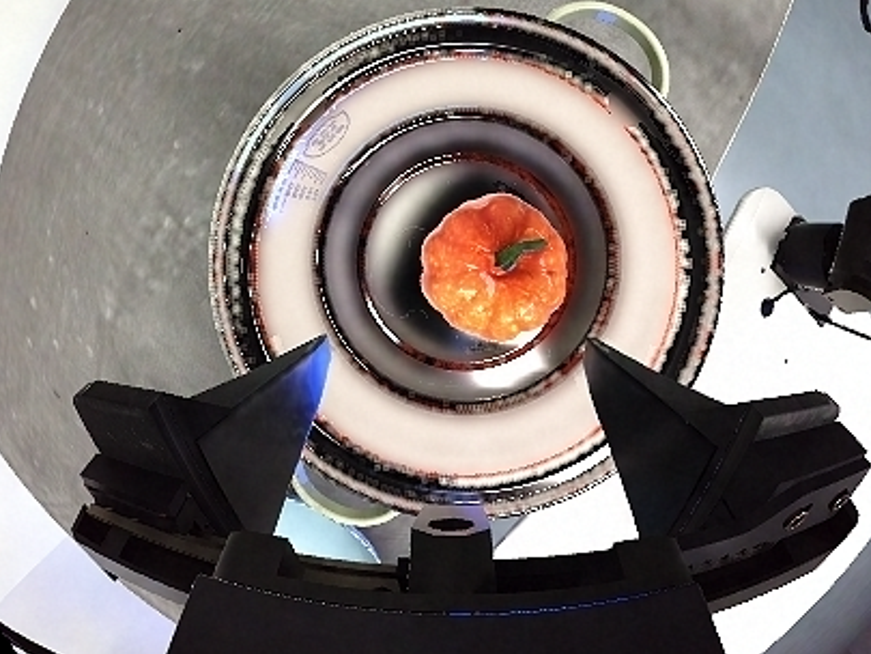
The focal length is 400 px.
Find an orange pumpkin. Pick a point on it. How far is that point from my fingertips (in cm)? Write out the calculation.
Where the fingertips would meet: pixel (456, 351), depth ≈ 13.4 cm
Orange pumpkin: pixel (493, 239), depth ≈ 18.6 cm
Forward = object depth - fingertip depth = 18.6 - 13.4 = 5.2 cm
Right of the fingertips ≈ 1.5 cm
Down from the fingertips ≈ -4.6 cm
Distance = √(forward² + right² + down²) = √(5.2² + 1.5² + (-4.6)²) = 7.1 cm
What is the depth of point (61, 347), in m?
0.284
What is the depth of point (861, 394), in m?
0.330
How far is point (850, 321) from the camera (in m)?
0.313
